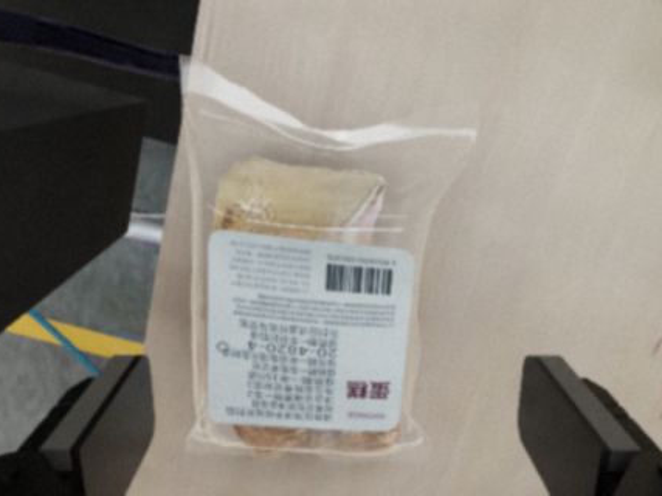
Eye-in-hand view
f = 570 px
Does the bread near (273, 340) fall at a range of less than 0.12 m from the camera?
nope
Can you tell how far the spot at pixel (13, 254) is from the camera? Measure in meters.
The spot at pixel (13, 254) sits about 0.367 m away.
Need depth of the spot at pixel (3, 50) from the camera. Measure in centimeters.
The spot at pixel (3, 50) sits about 75.0 cm away.
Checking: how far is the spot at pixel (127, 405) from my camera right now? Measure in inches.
It's 4.5 in away.
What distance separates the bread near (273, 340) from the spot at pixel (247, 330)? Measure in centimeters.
0.9 cm or so.
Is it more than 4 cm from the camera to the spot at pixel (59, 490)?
yep
